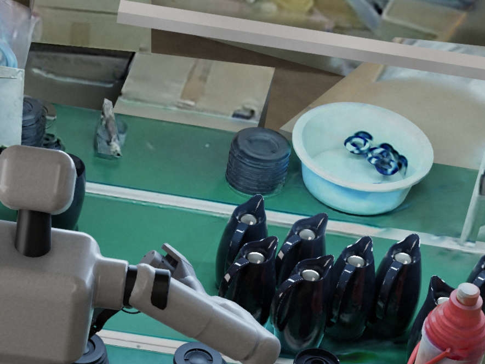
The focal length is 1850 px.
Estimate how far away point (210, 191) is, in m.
4.844
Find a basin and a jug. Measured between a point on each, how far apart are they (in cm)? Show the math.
Basin: at (340, 140), depth: about 504.1 cm
Jug: at (405, 294), depth: about 441.6 cm
Offset across the image: about 41.6 cm
Depth offset = 504.1 - 441.6 = 62.5 cm
Distance = sqrt(offset across the image^2 + depth offset^2) = sqrt(41.6^2 + 62.5^2) = 75.1 cm
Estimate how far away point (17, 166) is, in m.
3.505
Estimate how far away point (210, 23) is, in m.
4.128
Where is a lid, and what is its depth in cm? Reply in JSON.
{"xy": [193, 363], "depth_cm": 424.7}
